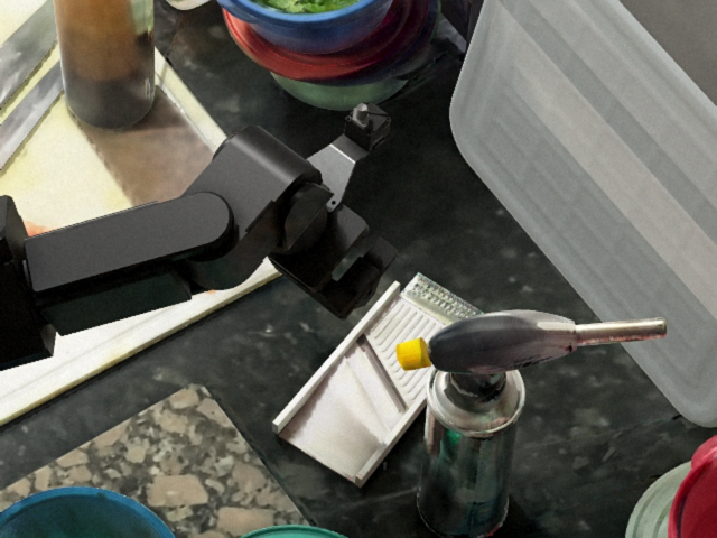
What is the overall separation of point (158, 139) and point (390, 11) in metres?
0.231

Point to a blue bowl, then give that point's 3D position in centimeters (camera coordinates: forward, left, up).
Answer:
(287, 25), at (206.5, 5.8, 19.9)

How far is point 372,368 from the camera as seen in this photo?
6.863 ft

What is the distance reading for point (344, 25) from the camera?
209.0cm

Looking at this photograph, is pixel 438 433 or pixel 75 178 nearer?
pixel 438 433

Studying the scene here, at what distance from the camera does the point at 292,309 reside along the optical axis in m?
2.129

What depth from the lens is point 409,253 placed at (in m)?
2.163

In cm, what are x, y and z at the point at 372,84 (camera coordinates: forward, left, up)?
(217.8, -1.2, 15.9)

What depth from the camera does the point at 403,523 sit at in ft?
6.652

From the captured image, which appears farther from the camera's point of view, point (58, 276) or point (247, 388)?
point (247, 388)

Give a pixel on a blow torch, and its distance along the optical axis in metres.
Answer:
(472, 465), 1.915 metres

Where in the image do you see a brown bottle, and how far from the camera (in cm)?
[113,47], 211.1 cm

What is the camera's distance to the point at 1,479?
6.679ft

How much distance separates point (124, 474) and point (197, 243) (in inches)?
12.82

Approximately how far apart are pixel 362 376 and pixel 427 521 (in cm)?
14.0

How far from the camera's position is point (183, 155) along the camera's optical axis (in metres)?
2.201

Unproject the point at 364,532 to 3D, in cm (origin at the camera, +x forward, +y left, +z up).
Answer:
(202.2, -0.5, -21.1)

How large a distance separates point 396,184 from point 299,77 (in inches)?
5.36

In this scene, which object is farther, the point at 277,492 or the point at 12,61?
the point at 12,61

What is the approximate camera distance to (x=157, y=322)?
211.0 centimetres
